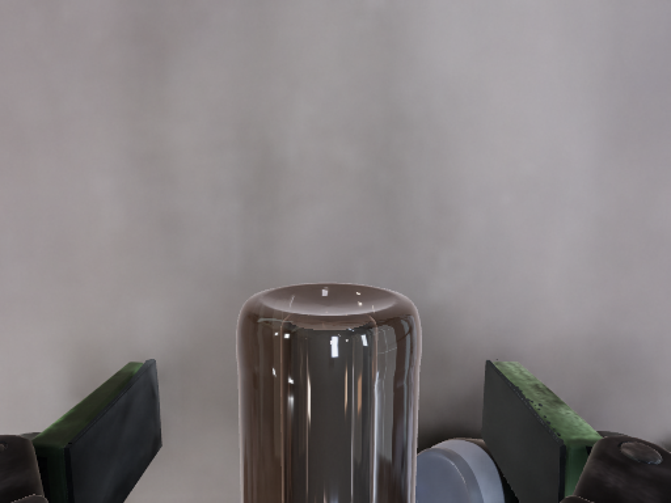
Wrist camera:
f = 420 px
hand-cam up/down offset from the tool axis to the point at x=414, y=146 ... up by 7.0 centimetres
hand-cam up/down offset from the tool axis to the point at x=7, y=143 ... up by 7.1 centimetres
hand-cam up/down offset from the tool axis to the point at x=357, y=21 ... up by 11.0 centimetres
the point at x=357, y=21 L-R distance from jaws ... right by 1.0 centimetres
required lateral move for the point at x=7, y=143 ... left
